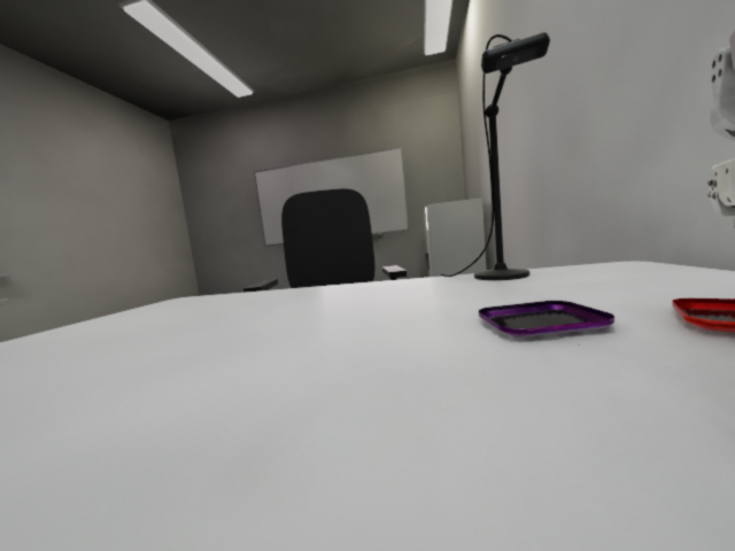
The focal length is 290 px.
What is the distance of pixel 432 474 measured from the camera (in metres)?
0.129

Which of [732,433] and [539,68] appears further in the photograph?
[539,68]

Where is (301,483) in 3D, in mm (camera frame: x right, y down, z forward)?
(-30, 94, 132)

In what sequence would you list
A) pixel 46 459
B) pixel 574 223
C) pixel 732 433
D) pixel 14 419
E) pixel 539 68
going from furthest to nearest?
pixel 539 68
pixel 574 223
pixel 14 419
pixel 46 459
pixel 732 433

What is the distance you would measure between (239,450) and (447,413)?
0.118 metres

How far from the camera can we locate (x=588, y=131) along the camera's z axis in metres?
0.874

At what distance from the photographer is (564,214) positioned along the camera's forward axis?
3.480 ft

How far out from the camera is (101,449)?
0.173 m

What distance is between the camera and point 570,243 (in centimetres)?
103.8

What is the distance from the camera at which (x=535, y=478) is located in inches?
4.79

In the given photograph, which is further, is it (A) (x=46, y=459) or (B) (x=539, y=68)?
(B) (x=539, y=68)

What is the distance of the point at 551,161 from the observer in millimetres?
1123

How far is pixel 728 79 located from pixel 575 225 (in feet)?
2.984

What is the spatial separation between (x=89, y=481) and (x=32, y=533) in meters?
0.027

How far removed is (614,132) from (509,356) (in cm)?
86.4

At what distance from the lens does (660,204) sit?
63.6 cm

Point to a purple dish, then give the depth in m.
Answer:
[572, 315], 0.317 m

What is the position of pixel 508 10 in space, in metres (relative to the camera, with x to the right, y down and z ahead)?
(0.698, -1.314, 1.447)

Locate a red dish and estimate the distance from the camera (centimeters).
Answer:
(719, 316), 26.9 centimeters
